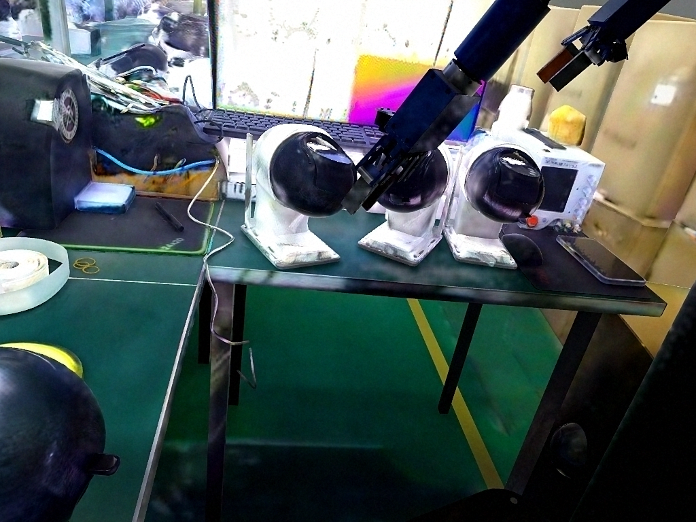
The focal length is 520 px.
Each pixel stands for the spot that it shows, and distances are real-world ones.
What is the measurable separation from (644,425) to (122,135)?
0.820 metres

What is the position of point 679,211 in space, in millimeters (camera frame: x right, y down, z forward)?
(989, -149, 1543)

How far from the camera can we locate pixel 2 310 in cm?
53.0

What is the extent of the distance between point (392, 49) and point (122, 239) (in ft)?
2.041

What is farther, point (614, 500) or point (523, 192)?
point (523, 192)

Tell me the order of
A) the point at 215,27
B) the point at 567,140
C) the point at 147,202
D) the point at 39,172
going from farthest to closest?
the point at 567,140 > the point at 215,27 > the point at 147,202 > the point at 39,172

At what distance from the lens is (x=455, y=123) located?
1.953ft

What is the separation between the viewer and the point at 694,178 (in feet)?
4.890

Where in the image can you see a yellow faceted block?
[569,131]

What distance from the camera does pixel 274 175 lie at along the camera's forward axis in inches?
26.36

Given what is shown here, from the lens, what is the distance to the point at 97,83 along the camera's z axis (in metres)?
0.819

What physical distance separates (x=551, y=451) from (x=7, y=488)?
3.155 feet

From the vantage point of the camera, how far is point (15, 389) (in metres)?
0.227

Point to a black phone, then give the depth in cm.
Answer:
(602, 255), 89.9 cm

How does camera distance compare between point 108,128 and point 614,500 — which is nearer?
point 614,500

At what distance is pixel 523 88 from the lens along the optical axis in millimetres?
1088

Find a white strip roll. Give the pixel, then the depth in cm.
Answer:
(18,290), 53.8 cm

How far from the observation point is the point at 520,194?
72.8 cm

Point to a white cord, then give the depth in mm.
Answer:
(216, 165), 849 mm

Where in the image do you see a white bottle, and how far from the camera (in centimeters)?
(514, 118), 110.7 centimeters

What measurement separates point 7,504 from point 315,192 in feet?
1.555

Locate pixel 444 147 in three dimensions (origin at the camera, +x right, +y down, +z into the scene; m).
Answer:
(0.142, -0.165, 0.756)
